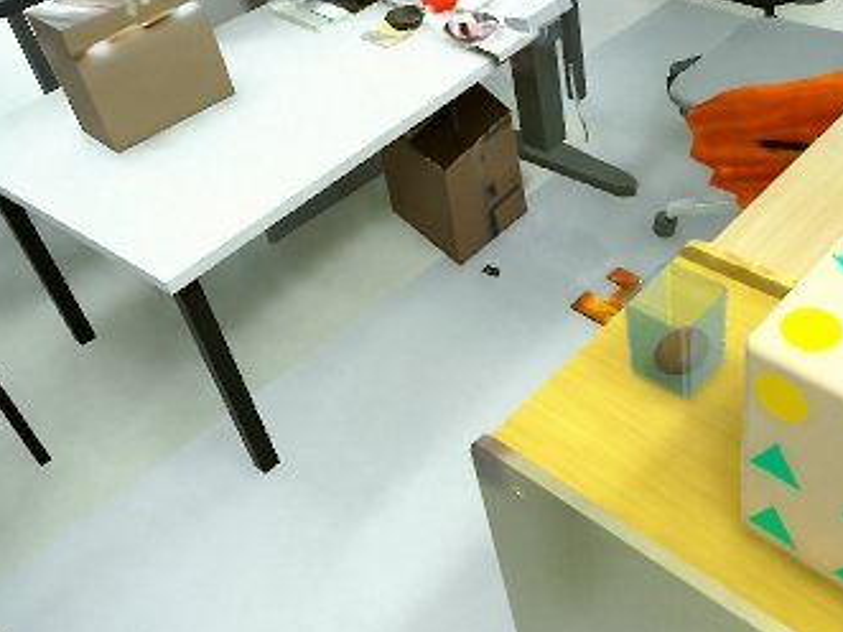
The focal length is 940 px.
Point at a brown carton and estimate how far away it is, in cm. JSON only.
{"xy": [123, 52], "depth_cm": 185.6}
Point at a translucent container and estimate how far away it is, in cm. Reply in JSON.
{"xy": [691, 307], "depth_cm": 74.2}
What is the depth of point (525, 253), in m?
2.462
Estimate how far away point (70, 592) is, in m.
1.797
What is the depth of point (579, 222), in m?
2.542
